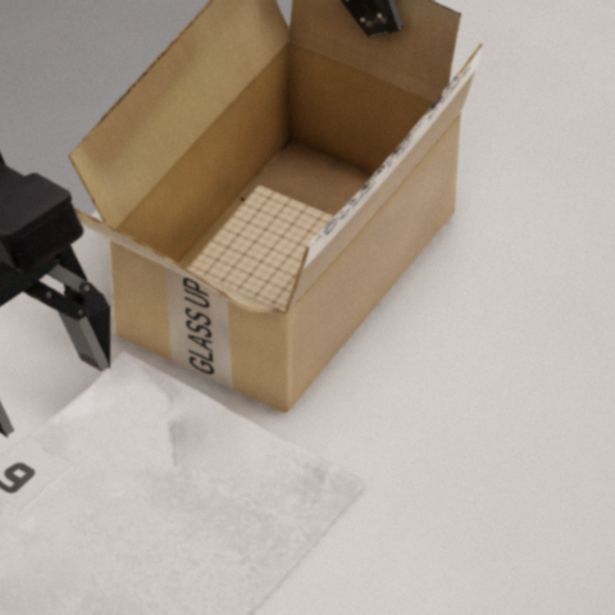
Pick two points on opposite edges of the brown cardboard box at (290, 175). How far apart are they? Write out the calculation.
True size ≈ 22.8 cm
Opposite edges: (153, 61), (404, 271)
Size in pixels = √((404 − 153)² + (271 − 61)²) = 327 px
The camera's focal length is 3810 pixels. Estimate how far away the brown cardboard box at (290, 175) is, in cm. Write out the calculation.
Depth = focal length × true size ÷ size in pixels = 3810 × 22.8 ÷ 327 = 265.7 cm
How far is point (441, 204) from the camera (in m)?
2.622
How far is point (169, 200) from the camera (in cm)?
257.4
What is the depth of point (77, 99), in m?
3.914
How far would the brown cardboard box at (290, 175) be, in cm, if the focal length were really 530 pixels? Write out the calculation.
Depth = focal length × true size ÷ size in pixels = 530 × 22.8 ÷ 327 = 37.0 cm
